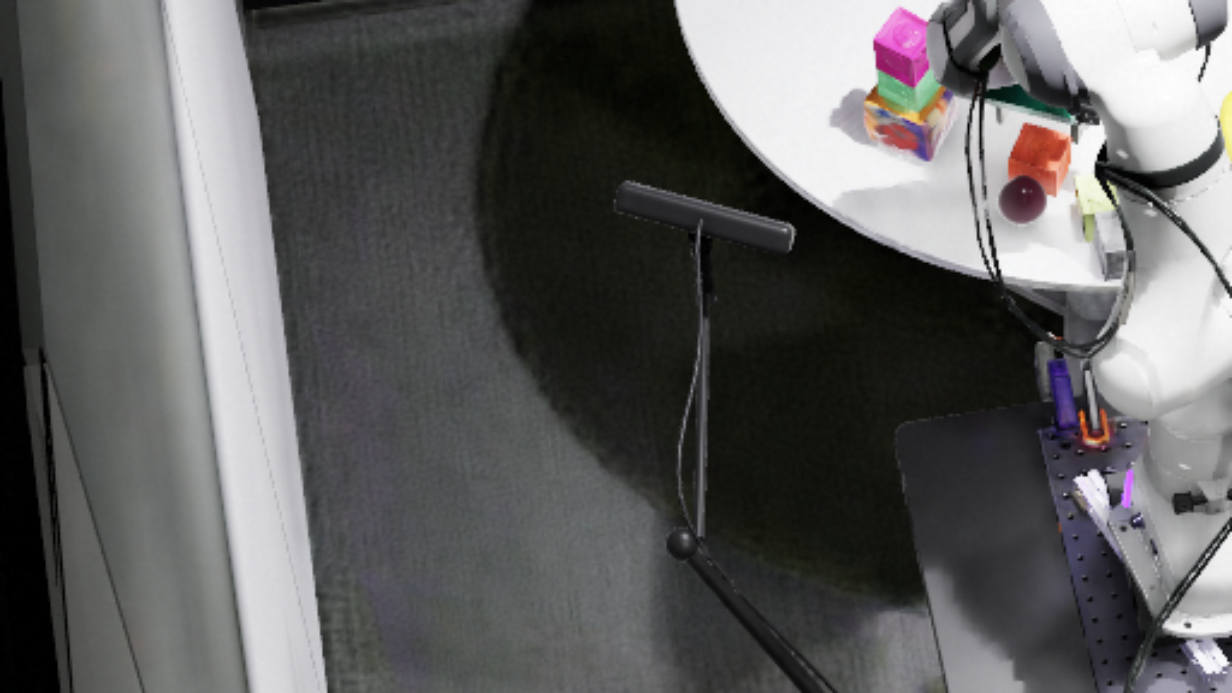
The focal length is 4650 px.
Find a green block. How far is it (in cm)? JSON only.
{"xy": [886, 87], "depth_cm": 510.2}
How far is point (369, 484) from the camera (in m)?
5.83
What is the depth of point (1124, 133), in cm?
433.7
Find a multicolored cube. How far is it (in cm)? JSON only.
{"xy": [889, 119], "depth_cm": 511.2}
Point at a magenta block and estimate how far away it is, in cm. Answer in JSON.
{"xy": [910, 68], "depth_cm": 502.2}
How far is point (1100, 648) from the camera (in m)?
4.75
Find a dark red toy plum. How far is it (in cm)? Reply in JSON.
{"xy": [1026, 203], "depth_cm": 506.3}
